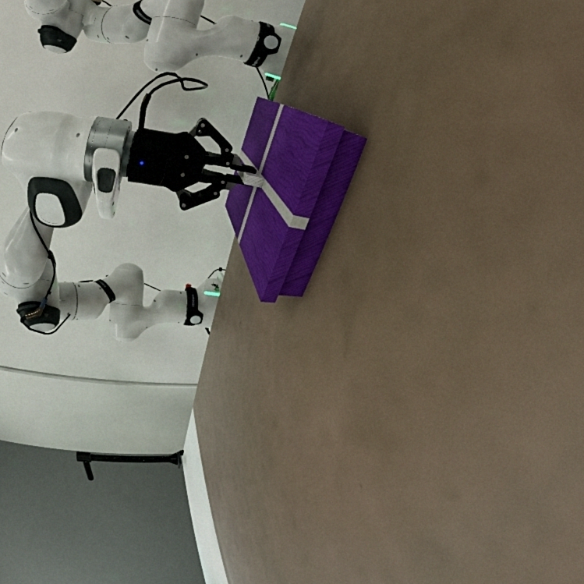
Q1. Depth order question: does the lid at (277, 207) come after point (565, 220) going away from the camera?
A1. Yes.

Q2. Depth of point (481, 33) from the viewer? In mm, please.
A2. 158 millimeters.

Q3. Tell me the distance between the box at (334, 185) and the lid at (277, 207). In mm, please.
A3. 75 millimeters.

